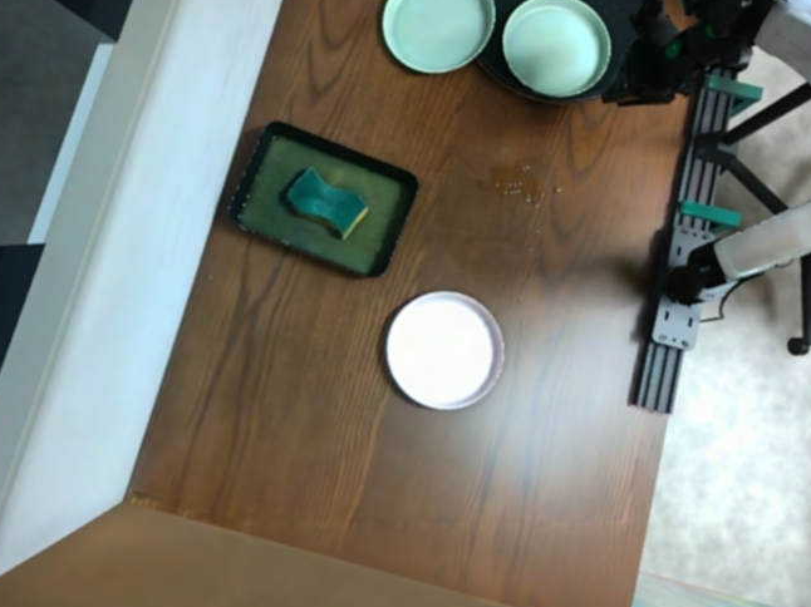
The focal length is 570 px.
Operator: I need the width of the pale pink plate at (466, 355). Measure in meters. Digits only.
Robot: 0.184
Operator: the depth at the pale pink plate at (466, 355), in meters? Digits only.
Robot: 0.924
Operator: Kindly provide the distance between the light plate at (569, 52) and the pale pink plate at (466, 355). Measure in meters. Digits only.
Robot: 0.562
